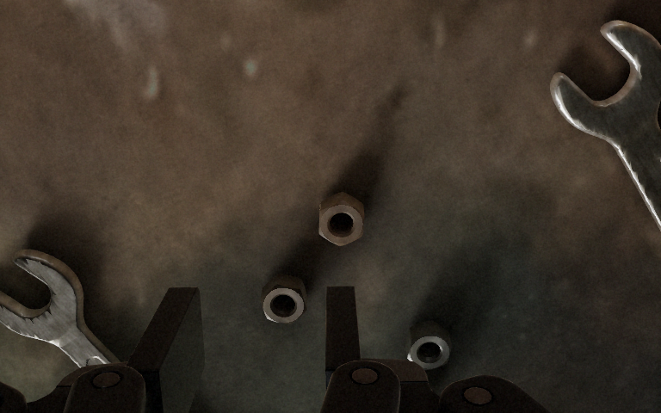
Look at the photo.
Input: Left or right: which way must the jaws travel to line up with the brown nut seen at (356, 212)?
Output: right
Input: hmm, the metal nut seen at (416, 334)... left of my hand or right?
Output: right
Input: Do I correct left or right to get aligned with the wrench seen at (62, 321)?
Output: left
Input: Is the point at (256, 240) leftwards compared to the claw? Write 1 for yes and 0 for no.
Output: 1
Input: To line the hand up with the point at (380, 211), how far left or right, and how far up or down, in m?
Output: 0.032 right, 0.005 up
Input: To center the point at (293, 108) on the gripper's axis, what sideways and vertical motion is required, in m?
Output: 0.004 right, 0.039 up
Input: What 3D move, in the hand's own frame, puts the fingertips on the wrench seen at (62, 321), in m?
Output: 0.078 left, 0.035 down, 0.066 forward
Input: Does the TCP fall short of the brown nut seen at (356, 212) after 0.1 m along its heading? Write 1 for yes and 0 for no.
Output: 0
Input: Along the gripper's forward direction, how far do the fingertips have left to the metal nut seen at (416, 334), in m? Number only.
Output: 0.067
